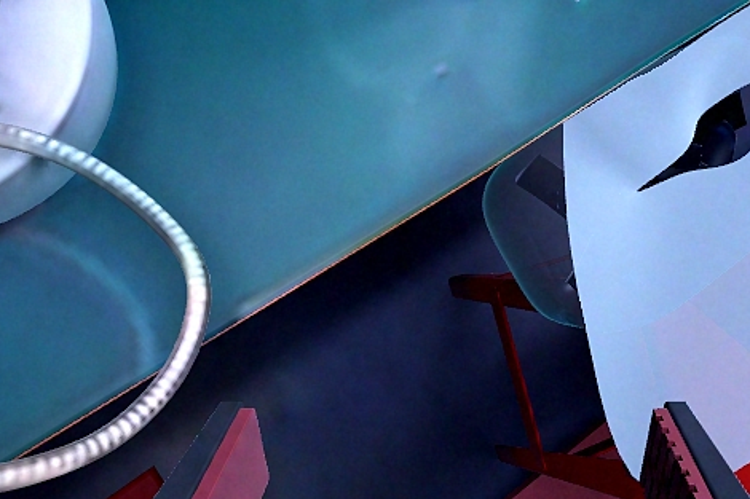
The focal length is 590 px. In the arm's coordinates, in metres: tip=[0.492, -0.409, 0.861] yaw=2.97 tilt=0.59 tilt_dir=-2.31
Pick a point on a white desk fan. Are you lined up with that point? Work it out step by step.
White desk fan: pixel (45, 101)
Where the gripper would land: (283, 325)
Gap right in the image ≈ -0.096 m
Gap up in the image ≈ 0.077 m
Image right, in the arm's axes = (cos(yaw), sin(yaw)) = (cos(2.97), sin(2.97)) = (-0.985, 0.171)
Image up, in the arm's axes = (-sin(yaw), cos(yaw)) = (-0.171, -0.985)
Move = gap right × image right + gap up × image up = -0.096 × (-0.985, 0.171) + 0.077 × (-0.171, -0.985) = (0.081, -0.092) m
Target = tip + move = (0.492, -0.409) + (0.081, -0.092) = (0.573, -0.501) m
Distance to move = √(0.081² + (-0.092)²) = 0.123 m
Lined up (within 0.02 m)? 0.123 ≥ 0.02, so no
